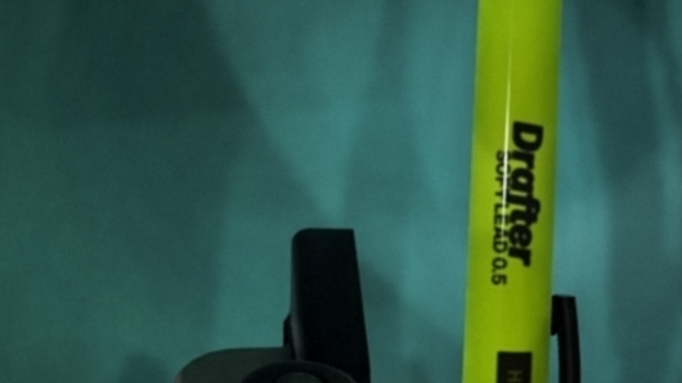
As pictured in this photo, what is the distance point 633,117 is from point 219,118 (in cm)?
7.1

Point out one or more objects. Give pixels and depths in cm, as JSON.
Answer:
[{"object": "yellow green pencil", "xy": [524, 216], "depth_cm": 20.1}]

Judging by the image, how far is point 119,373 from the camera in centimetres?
22.3

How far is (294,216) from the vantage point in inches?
9.68

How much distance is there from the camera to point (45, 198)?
0.711 feet

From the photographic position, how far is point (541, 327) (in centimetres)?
20.2

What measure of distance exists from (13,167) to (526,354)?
0.081 metres

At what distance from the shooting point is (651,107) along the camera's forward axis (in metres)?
0.244

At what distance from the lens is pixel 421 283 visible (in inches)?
9.94

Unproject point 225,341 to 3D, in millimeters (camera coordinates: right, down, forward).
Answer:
(-20, 26, 241)

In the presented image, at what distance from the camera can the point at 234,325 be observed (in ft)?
0.796

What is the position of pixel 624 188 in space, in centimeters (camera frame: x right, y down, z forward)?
(5.0, 0.0, 25.0)

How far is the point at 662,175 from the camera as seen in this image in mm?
248
